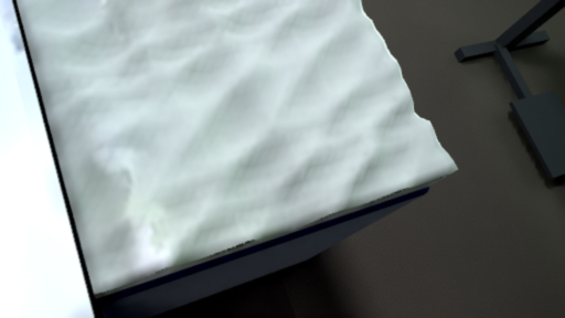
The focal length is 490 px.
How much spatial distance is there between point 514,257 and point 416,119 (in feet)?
3.357

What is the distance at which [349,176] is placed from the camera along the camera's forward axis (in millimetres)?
719

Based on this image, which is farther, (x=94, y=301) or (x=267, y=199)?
(x=94, y=301)

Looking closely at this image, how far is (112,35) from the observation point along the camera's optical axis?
0.738 meters

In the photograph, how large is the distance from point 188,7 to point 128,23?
94 mm

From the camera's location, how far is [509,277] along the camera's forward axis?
155.9 cm

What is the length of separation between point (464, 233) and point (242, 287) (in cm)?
74.5

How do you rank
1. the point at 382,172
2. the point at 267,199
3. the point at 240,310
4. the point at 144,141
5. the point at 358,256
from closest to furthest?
the point at 144,141, the point at 267,199, the point at 382,172, the point at 240,310, the point at 358,256

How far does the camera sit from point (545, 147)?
1722mm

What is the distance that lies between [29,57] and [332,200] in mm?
1076

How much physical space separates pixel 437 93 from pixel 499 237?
53.9 cm

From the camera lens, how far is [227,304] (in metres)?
1.279

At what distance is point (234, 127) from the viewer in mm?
739

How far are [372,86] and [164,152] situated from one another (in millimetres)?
362

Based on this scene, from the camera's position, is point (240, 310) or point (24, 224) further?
point (240, 310)

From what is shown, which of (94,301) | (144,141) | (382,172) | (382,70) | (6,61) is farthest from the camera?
(94,301)

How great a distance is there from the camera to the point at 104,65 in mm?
704

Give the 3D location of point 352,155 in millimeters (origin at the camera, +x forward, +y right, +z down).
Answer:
(748, 107, -6)

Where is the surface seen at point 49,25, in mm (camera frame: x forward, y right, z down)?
(690, -328, -187)

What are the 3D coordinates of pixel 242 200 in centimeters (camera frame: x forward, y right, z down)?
(68.9, -5.7, 5.8)

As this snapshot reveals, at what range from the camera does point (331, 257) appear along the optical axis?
1.410 m

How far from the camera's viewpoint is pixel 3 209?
52.2 cm

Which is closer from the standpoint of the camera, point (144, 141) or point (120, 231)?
point (120, 231)
